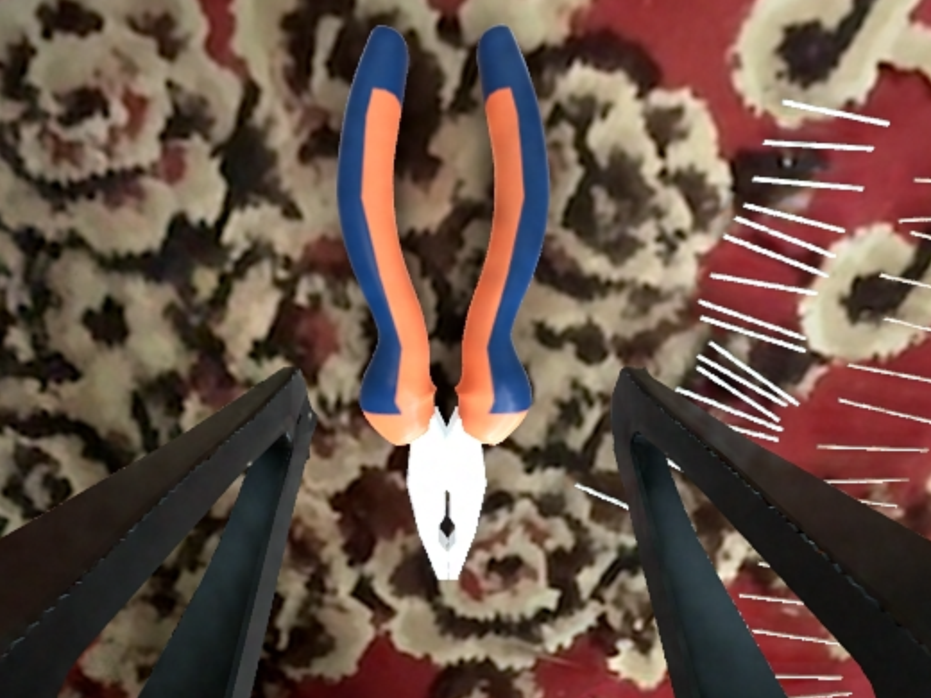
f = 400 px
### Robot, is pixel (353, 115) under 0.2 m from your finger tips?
yes

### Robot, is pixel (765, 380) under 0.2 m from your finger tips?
yes

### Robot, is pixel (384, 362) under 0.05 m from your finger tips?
yes

